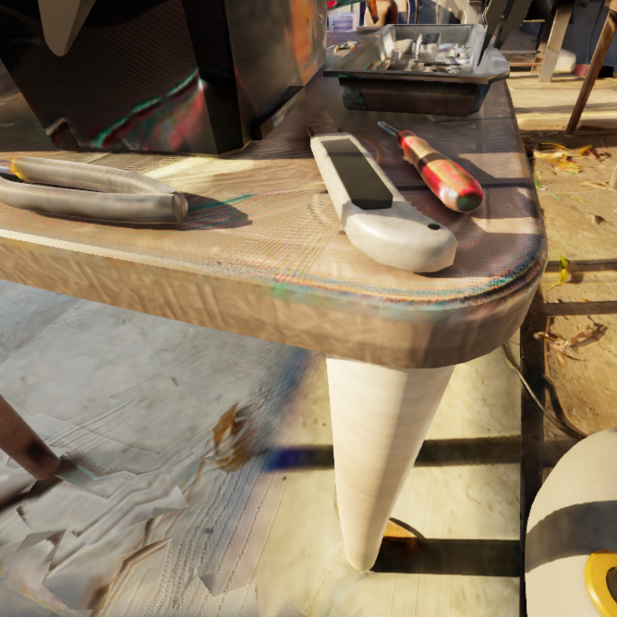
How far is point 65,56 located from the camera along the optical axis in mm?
180

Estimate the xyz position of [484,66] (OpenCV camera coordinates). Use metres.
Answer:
(0.146, -0.201, 0.251)

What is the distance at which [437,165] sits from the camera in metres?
0.143

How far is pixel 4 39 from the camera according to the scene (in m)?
0.181

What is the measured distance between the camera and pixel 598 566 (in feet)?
1.374

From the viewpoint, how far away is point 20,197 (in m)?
0.159

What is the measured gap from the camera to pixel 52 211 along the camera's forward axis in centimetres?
15.9

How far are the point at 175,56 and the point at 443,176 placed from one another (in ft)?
0.461

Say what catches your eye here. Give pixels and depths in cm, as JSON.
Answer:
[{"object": "grey-handled pliers", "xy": [120, 199], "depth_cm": 14.5}]

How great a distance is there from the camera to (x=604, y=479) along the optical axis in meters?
0.481

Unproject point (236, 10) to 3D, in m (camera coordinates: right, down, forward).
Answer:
(-0.033, -0.154, 0.165)

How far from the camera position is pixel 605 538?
0.438 m

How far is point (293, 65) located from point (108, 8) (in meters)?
0.150

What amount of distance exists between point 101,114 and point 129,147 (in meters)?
0.021
